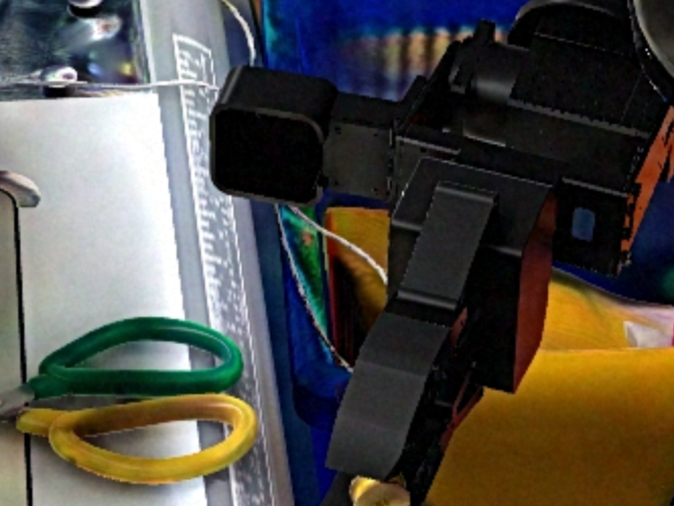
Query: How much distance separates the camera from the yellow bobbin at (384, 504)?
Result: That's 1.23 meters.
Query: I need the actual distance from the spot at (632, 143) to the spot at (338, 122), not the on-screen one.
Result: I'd say 0.12 meters.
Query: How long would a straight line from the yellow bobbin at (384, 504) to the spot at (656, 305) be?
Result: I'd say 1.05 meters.
Query: What's the as-the-crow-flies distance from the spot at (319, 90) to the spot at (214, 376)?
Result: 0.28 meters or so.
Query: Depth estimate for the spot at (338, 122), please.
Result: Roughly 1.36 meters from the viewpoint.
Query: The spot at (31, 385) or the spot at (632, 143): which one is nearer the camera?
Result: Looks like the spot at (632, 143).
Query: What depth would a depth sensor at the camera report for the spot at (214, 376)?
Result: Roughly 1.62 meters from the viewpoint.
